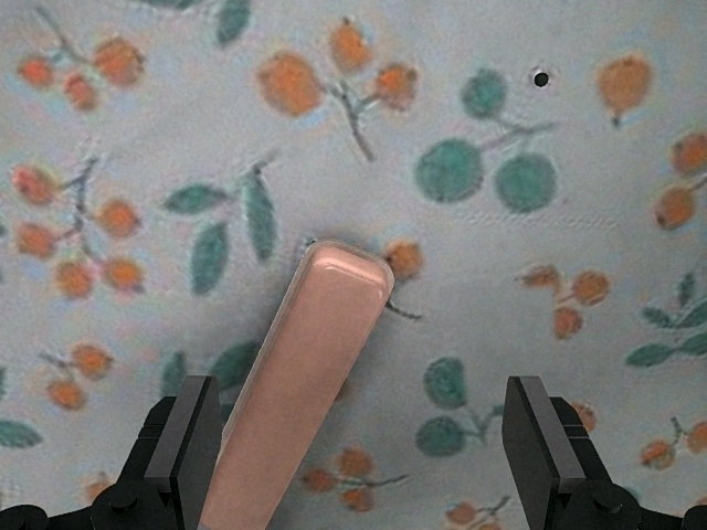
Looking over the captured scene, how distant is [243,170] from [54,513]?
0.862ft

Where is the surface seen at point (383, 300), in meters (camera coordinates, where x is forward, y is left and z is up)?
(0.311, -0.015, -0.018)

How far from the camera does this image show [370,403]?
36.7 centimetres

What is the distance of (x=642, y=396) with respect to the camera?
367 millimetres

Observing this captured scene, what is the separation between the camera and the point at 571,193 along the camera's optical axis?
1.032 ft

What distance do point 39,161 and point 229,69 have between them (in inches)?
4.12

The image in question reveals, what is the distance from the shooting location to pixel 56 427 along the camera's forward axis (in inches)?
14.63

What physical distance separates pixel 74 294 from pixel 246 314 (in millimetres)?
92

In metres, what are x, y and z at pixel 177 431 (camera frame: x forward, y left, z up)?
(0.136, 0.038, -0.036)

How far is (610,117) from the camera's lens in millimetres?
299

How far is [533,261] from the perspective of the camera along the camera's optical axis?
0.330 m

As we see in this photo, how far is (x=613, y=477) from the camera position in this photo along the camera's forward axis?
393 mm

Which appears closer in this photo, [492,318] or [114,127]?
[114,127]

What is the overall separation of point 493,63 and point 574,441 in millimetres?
199

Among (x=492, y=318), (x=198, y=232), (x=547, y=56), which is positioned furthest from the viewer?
(x=492, y=318)

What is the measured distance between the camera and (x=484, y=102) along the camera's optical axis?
0.969 ft

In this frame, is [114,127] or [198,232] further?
[198,232]
